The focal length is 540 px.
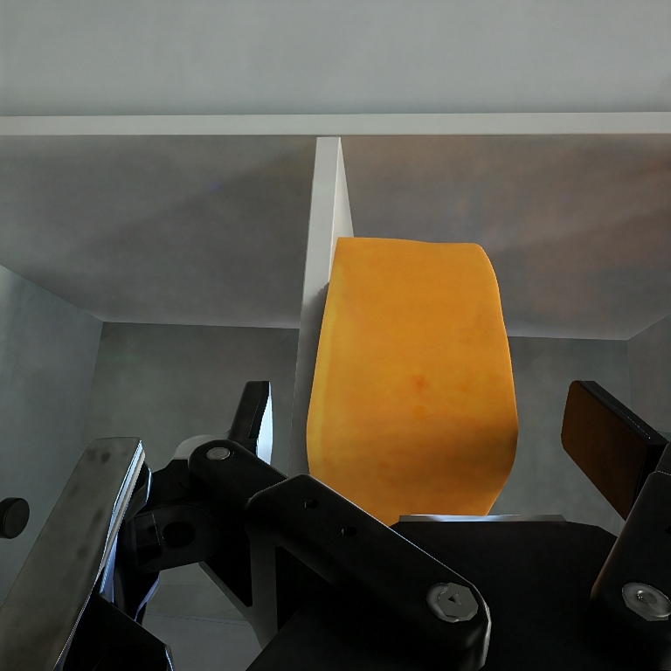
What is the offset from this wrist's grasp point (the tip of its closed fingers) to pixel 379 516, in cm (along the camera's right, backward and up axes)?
(-1.0, -0.2, -4.1)

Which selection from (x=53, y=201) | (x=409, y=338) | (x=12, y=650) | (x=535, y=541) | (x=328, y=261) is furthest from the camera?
(x=53, y=201)

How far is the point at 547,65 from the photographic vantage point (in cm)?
20.1

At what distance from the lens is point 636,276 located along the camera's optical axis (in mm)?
316

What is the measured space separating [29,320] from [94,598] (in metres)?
0.380

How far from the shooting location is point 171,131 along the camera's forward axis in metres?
0.210

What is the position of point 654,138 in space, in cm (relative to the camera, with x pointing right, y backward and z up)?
(11.4, -19.3, 7.0)

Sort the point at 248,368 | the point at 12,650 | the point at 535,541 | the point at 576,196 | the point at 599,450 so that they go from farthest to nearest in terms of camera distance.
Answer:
the point at 248,368, the point at 576,196, the point at 599,450, the point at 535,541, the point at 12,650

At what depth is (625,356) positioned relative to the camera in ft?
1.459

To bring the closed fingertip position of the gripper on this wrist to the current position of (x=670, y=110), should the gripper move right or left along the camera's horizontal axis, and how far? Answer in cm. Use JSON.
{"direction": "right", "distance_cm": 9.9}

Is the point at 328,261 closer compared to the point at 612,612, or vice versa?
the point at 612,612

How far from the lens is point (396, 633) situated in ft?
0.227

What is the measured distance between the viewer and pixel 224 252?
32.0 cm

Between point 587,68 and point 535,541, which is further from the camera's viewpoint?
point 587,68

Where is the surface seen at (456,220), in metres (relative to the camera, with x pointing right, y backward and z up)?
(0.059, -0.263, 0.056)

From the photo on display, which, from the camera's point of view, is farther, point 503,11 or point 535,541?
point 503,11

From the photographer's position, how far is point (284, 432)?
45.6 centimetres

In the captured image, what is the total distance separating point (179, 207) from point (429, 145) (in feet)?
0.425

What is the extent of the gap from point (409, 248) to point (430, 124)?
4.6 cm

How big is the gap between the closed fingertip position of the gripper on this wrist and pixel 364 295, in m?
0.036

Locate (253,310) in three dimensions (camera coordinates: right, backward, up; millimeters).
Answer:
(-65, -433, 20)

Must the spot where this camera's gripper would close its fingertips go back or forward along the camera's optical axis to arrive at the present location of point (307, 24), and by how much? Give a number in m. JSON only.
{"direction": "forward", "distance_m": 0.039}

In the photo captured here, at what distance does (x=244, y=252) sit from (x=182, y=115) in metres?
0.113

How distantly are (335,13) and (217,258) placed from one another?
0.528ft

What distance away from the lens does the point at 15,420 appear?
387mm

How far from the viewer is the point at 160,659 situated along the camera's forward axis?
0.065 metres

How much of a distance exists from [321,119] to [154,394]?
338 mm
